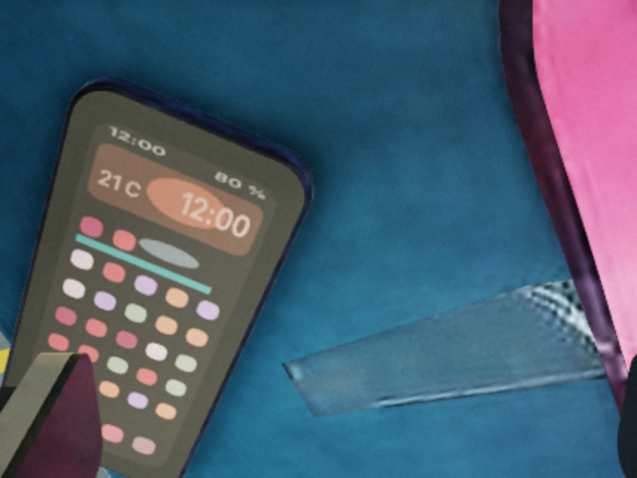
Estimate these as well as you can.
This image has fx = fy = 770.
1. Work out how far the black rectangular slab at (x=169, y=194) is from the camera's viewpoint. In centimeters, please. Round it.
About 26 cm
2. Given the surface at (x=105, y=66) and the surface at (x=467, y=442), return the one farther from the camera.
The surface at (x=467, y=442)
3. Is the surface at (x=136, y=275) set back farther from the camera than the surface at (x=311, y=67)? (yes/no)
Yes
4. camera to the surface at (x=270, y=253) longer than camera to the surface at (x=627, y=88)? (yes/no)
Yes
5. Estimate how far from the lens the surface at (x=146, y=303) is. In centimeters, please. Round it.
About 28 cm
